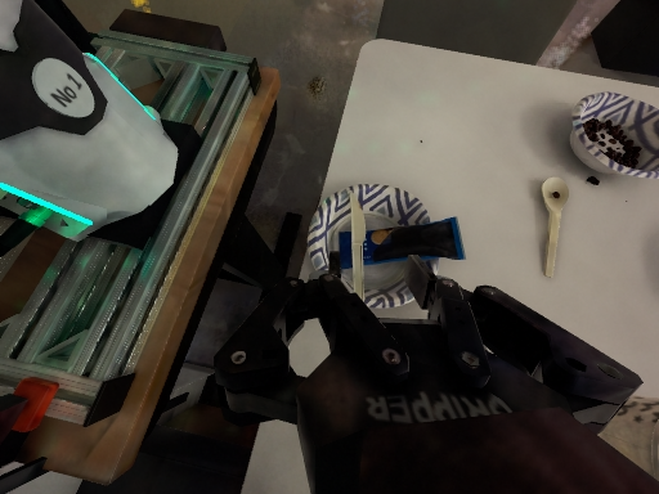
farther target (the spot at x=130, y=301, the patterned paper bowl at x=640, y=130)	the patterned paper bowl at x=640, y=130
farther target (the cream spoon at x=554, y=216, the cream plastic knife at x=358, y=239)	the cream spoon
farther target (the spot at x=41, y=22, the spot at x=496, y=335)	the spot at x=41, y=22
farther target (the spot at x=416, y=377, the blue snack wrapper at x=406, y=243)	the blue snack wrapper at x=406, y=243
